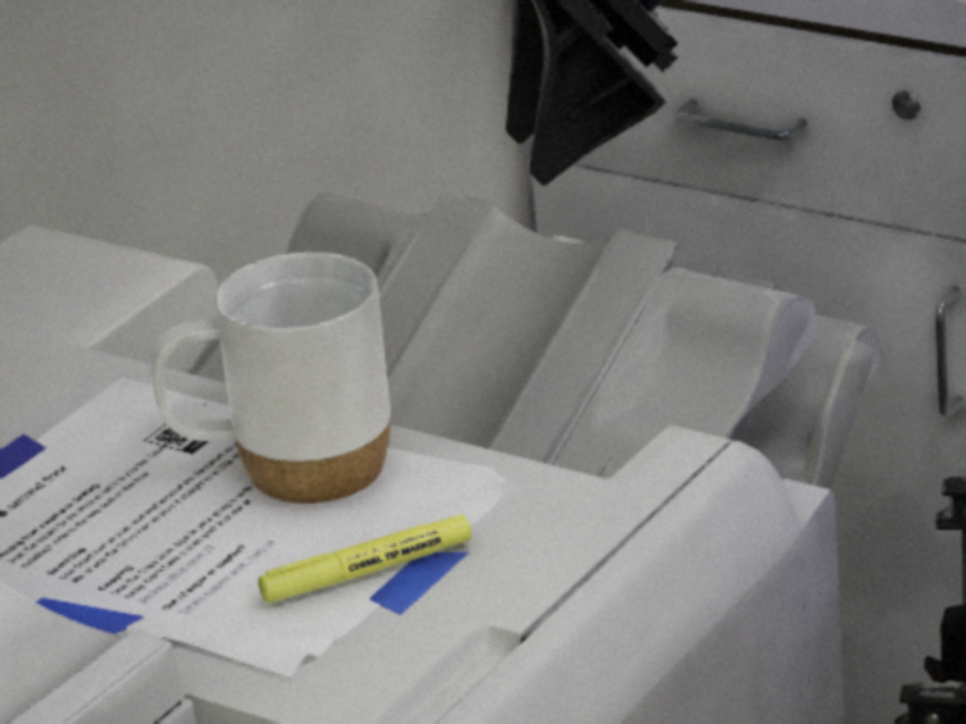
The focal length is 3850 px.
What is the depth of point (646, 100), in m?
1.975
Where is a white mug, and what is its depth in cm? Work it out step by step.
Location: (312, 430)
Opposite edges: (257, 262), (280, 499)
Size in pixels = √((280 − 257)² + (499 − 262)²) = 238 px
Physical size ≈ 13.1 cm
Depth = focal length × physical size ÷ size in pixels = 3850 × 13.1 ÷ 238 = 211.9 cm
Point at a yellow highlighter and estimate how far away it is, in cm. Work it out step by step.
Location: (361, 562)
Opposite edges: (341, 565), (469, 526)
Size in pixels = √((469 − 341)² + (565 − 526)²) = 134 px
Physical size ≈ 7.4 cm
Depth = focal length × physical size ÷ size in pixels = 3850 × 7.4 ÷ 134 = 212.6 cm
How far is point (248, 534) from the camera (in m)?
2.086
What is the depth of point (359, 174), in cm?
309.8
